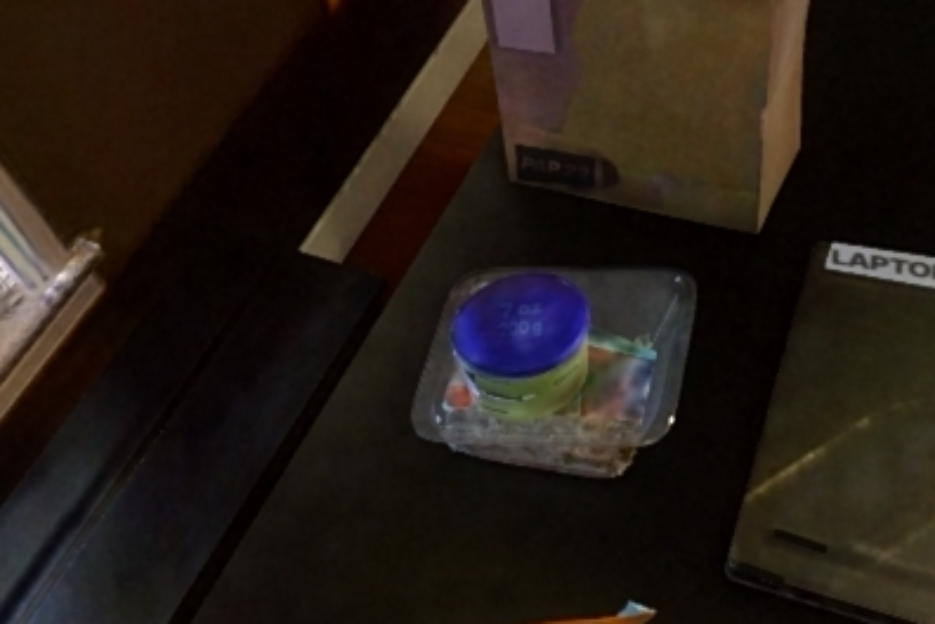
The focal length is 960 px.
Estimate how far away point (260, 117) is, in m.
1.50
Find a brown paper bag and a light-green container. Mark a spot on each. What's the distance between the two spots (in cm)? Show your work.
Brown paper bag: at (605, 15), depth ≈ 65.6 cm
Light-green container: at (570, 381), depth ≈ 64.8 cm
Offset across the image ≈ 25.3 cm
Depth offset = 65.6 − 64.8 = 0.8 cm
Straight-line distance = √(offset across the image² + depth offset²) = √(25.3² + 0.8²) = 25.3 cm
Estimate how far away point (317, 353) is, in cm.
119.6
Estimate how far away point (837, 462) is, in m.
0.65
